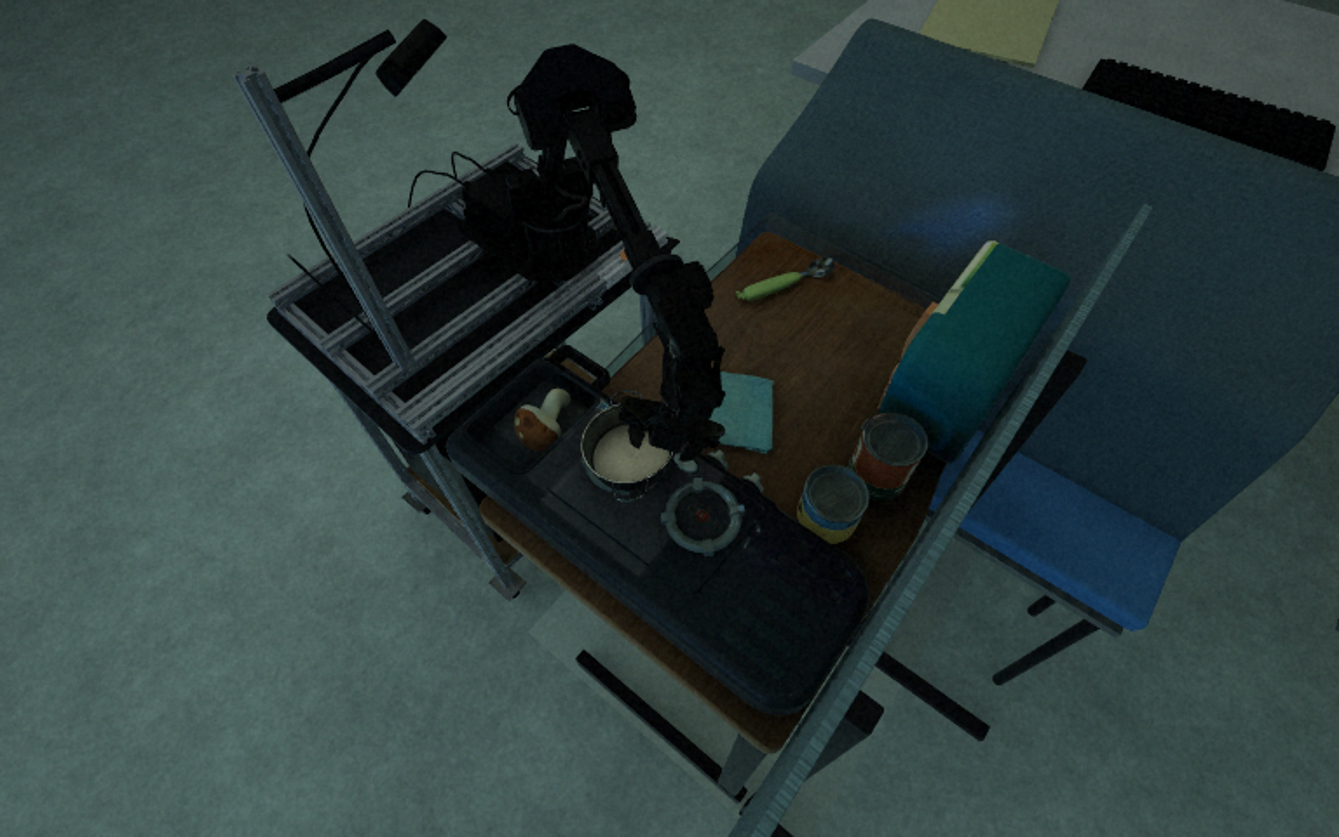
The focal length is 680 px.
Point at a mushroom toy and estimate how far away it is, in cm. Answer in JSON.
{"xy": [543, 421], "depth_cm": 76.0}
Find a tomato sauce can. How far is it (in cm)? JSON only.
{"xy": [877, 485], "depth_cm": 73.0}
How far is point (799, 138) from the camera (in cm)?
104.3
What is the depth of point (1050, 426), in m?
0.970
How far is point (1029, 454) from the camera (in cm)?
101.3
